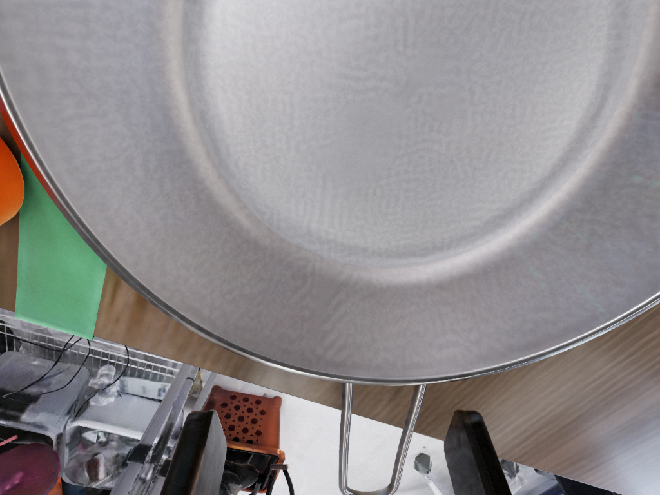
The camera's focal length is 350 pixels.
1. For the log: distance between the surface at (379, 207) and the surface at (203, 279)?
4.7 cm
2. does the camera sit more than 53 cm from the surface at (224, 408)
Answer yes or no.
Yes.
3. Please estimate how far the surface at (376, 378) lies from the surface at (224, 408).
Somewhere around 126.3 cm.
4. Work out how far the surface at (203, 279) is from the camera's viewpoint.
It's about 8.2 cm away.
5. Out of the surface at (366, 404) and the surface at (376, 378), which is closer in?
I'd say the surface at (376, 378).
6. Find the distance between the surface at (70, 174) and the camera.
I'd say 6.3 cm.
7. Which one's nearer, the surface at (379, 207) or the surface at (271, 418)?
I'd say the surface at (379, 207).
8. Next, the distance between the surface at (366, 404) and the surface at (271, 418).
About 120.9 cm.
